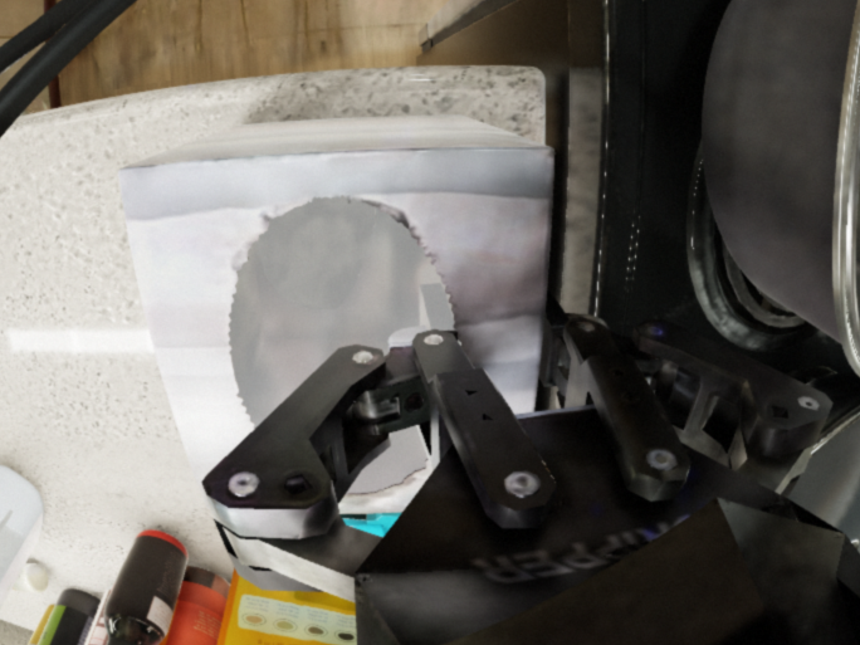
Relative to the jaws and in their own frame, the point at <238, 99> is 4 inches left, 3 inches up and 4 inches forward.
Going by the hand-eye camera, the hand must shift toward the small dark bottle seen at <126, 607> down.
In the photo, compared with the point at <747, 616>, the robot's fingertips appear higher.
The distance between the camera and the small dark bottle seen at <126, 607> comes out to 10 inches.
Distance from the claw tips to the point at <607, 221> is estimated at 3 inches.
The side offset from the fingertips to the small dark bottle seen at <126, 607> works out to 9 inches left.
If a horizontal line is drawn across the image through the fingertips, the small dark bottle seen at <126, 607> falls below it.
